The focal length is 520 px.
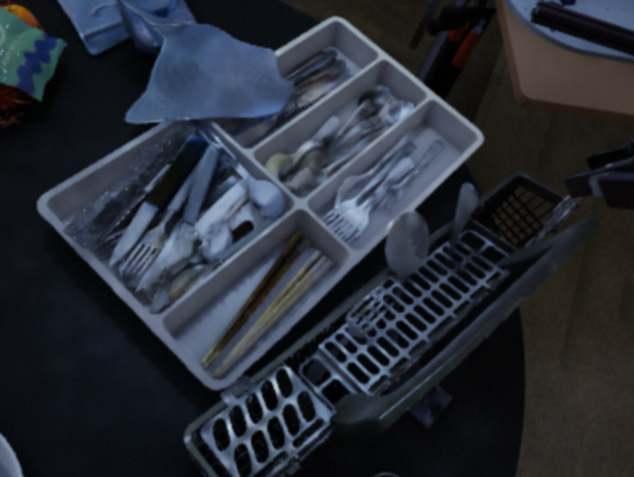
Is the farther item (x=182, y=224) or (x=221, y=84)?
(x=221, y=84)

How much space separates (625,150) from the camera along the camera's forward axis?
1.501 ft

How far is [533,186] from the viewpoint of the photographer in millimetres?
579

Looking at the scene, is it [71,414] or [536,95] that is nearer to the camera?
[71,414]

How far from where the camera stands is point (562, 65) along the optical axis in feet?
2.705

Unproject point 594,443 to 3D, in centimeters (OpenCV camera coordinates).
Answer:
(74.5, 55.2, 135.1)

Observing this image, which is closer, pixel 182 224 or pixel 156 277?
pixel 156 277

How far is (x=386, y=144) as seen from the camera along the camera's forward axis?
71.4cm

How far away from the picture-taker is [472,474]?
0.548m

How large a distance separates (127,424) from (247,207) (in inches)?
11.02

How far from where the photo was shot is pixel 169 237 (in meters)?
0.582

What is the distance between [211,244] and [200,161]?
0.109 m

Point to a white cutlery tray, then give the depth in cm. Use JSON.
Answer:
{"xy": [238, 279], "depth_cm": 60.0}

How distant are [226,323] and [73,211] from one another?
0.219m

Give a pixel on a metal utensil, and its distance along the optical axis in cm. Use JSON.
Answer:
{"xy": [467, 203], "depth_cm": 44.8}

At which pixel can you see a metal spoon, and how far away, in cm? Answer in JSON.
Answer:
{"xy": [401, 240], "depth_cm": 46.8}

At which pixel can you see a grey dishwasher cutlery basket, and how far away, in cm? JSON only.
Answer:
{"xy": [420, 311], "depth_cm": 55.1}

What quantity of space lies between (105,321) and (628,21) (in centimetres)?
95.0

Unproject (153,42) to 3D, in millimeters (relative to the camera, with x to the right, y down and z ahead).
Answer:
(-204, -243, 657)

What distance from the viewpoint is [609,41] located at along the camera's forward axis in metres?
0.846

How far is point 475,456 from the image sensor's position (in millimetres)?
558
